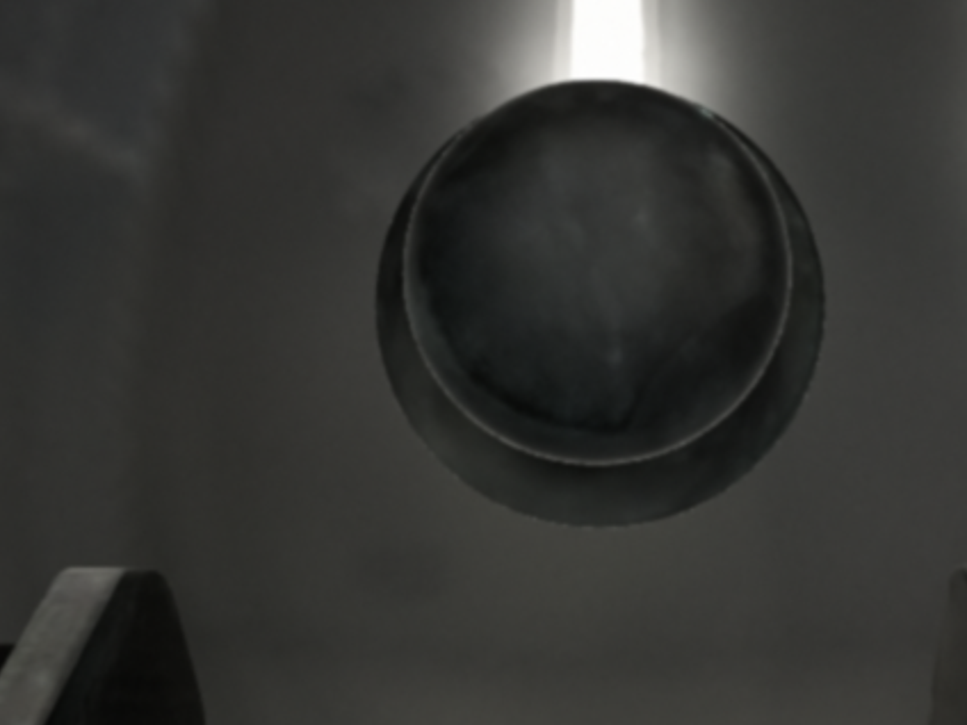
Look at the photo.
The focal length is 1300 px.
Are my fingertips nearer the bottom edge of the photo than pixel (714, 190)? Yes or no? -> yes
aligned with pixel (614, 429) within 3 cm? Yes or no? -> yes
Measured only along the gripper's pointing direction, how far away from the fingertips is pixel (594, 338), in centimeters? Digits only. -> 4.4
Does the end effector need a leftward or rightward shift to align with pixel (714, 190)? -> right
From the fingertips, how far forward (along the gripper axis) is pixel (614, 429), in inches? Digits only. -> 1.6
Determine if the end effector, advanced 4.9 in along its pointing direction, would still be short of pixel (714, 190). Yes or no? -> no
